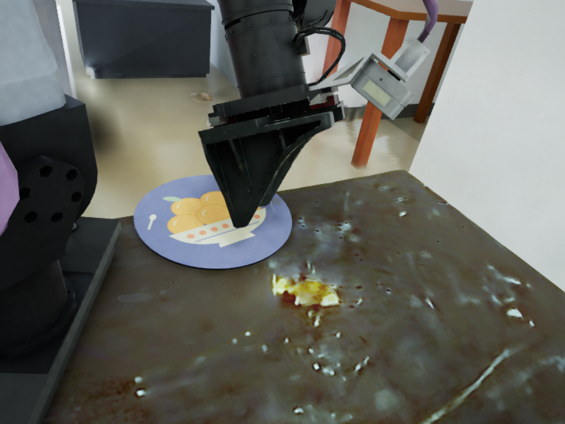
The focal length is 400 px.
I want the depth gap: how far behind pixel <0, 22> is pixel <325, 79> in cm? Return JSON.
Answer: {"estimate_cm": 12.5}
Pick the farther one: pixel <403, 213> or pixel <215, 261>. Return JSON.
Answer: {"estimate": "pixel <403, 213>"}
What's the depth to pixel <309, 185> in cm? Return JSON.
Answer: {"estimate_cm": 186.0}
From where the camera sits, does pixel <180, 156> lie nearer than pixel <178, 314>? Return JSON.
Answer: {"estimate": false}
Using depth, how far is pixel <180, 156> from pixel <0, 22> in cm? Return JSON.
Answer: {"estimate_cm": 180.1}
What distance is there between pixel <325, 79> and pixel <309, 185> in cm? Return JSON.
Answer: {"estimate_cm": 158.0}
Q: distance between pixel <403, 213> and pixel <178, 314> in cm? Return JSON.
Answer: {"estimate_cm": 28.4}
